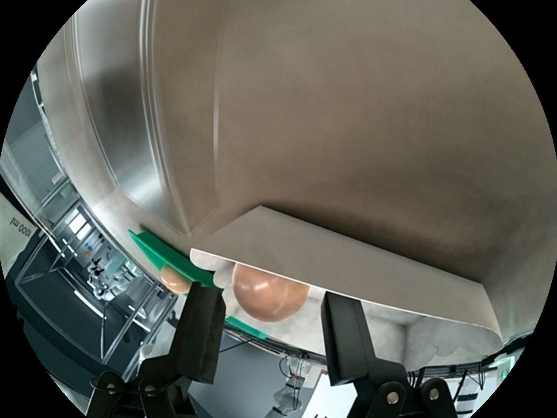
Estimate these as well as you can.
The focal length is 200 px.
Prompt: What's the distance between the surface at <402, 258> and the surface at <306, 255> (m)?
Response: 0.050 meters

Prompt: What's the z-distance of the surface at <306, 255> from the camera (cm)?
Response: 6.4 centimeters

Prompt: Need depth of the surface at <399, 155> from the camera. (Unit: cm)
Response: 5.2 centimeters

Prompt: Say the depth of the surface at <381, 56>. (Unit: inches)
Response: 1.4 inches

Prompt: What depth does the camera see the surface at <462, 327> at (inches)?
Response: 2.7 inches

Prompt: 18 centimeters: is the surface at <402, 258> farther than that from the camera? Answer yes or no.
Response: no

